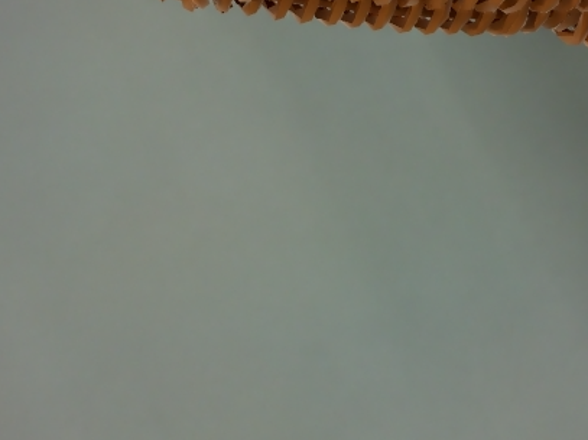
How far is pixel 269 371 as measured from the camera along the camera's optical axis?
1.292 feet

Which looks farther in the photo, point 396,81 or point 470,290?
point 396,81

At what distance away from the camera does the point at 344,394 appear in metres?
0.392

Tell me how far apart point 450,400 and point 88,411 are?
0.122 metres

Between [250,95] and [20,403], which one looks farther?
[250,95]

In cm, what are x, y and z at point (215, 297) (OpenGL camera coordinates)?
(-2.7, -2.7, -40.3)

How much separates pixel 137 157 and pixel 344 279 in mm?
88

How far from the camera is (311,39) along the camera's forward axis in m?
0.447

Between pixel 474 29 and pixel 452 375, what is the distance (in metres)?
0.184

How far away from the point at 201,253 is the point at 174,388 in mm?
50

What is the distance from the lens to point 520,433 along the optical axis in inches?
15.31

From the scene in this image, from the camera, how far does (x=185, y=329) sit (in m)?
0.398

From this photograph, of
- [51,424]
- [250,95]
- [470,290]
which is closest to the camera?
[51,424]

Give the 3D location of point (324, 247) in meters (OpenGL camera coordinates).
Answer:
(0.011, -0.010, -0.413)

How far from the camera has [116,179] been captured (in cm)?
41.9

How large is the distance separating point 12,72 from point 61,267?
0.265 feet

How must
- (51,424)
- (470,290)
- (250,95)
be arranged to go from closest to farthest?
(51,424), (470,290), (250,95)

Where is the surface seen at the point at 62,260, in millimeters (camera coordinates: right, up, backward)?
(-80, -14, -406)

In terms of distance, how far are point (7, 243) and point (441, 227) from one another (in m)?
0.154

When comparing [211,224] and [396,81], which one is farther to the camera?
[396,81]

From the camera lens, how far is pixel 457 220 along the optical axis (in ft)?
1.377

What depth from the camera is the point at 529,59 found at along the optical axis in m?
0.449

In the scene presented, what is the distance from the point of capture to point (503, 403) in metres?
0.393
